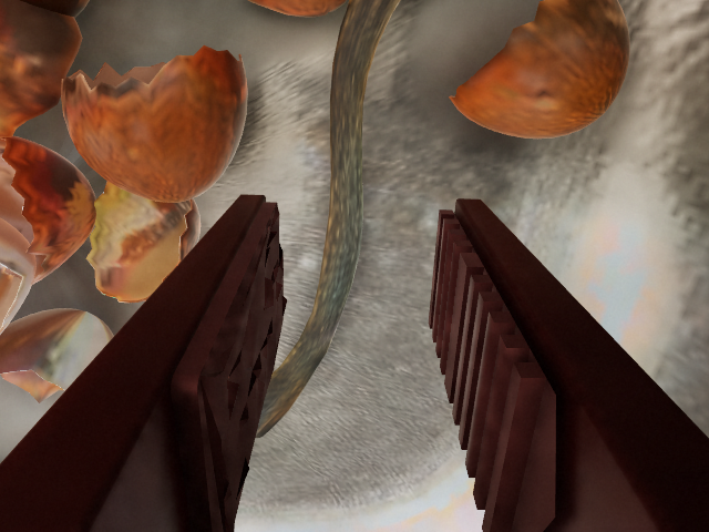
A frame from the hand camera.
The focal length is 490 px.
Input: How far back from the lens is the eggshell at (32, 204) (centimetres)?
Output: 12.2 cm.
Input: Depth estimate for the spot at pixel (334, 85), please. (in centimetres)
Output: 14.7 cm.
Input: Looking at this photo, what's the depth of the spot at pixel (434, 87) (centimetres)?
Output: 15.2 cm.
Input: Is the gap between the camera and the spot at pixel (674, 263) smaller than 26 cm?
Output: Yes.
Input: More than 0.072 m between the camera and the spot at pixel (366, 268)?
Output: Yes.
